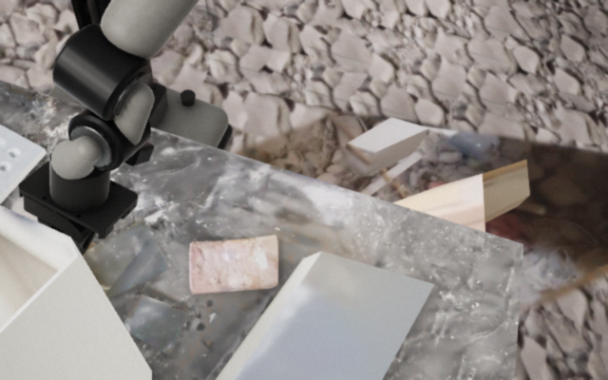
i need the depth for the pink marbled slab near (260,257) 73 centimeters
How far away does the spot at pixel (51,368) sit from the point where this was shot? 50 centimeters
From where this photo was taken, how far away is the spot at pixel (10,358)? 46 centimeters
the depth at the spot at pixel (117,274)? 70 centimeters
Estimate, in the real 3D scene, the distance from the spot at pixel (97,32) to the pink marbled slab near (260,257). 35 centimeters
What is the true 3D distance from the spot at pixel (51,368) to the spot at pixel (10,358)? 5 centimeters
